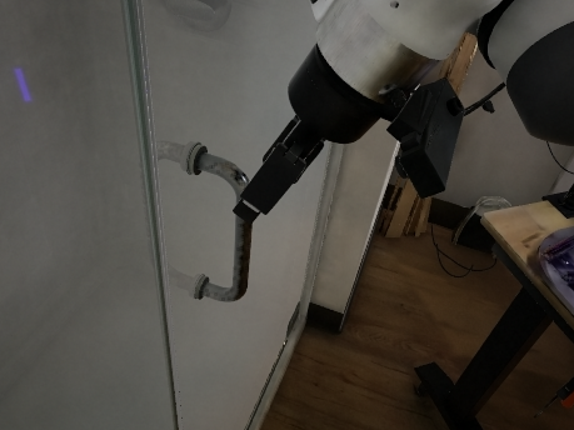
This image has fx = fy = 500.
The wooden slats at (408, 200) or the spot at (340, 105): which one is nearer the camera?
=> spot at (340, 105)
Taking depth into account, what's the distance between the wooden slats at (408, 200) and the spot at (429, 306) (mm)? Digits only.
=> 448
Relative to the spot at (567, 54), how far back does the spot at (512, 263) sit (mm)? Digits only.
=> 750
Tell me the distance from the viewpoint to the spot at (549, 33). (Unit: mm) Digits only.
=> 298
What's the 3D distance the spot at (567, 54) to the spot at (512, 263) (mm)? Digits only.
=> 838
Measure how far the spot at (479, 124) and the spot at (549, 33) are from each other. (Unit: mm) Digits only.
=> 1752
